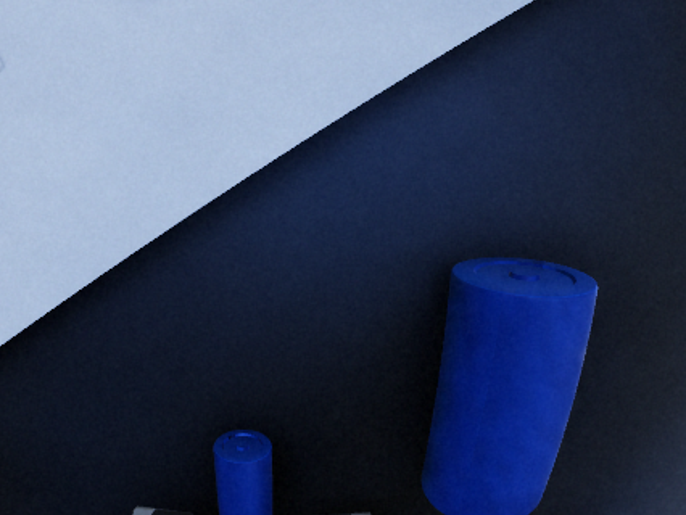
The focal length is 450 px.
What is the depth value of the large blue cylinder at (506, 324)?
a) 5.0 centimetres
b) 8.2 centimetres
b
how far is it the spot at pixel (638, 358) to the large blue cylinder at (506, 324)
a) 18.7 centimetres
b) 27.9 centimetres
c) 8.4 centimetres
d) 12.5 centimetres
c
Is the spot at pixel (306, 321) more remote from the camera than the spot at pixel (561, 332)?
a) Yes
b) No
a
Which object, the spot at pixel (400, 36) or the spot at pixel (617, 449), has more distance to the camera?
a) the spot at pixel (400, 36)
b) the spot at pixel (617, 449)
b
Quick one: depth of the spot at pixel (277, 338)?
a) 15.5 centimetres
b) 10.8 centimetres
b
Give me the range from the camera to the spot at pixel (638, 358).
a) 12.7 centimetres
b) 6.8 centimetres
c) 2.0 centimetres
d) 3.7 centimetres
a
Camera distance of the spot at pixel (208, 28)?
a) 8.3 centimetres
b) 12.8 centimetres
c) 30.3 centimetres
d) 19.7 centimetres
a
What's the straight distance from the spot at pixel (561, 332) over to the spot at pixel (208, 28)?
a) 19.2 centimetres
b) 9.3 centimetres
c) 4.5 centimetres
d) 39.8 centimetres
b
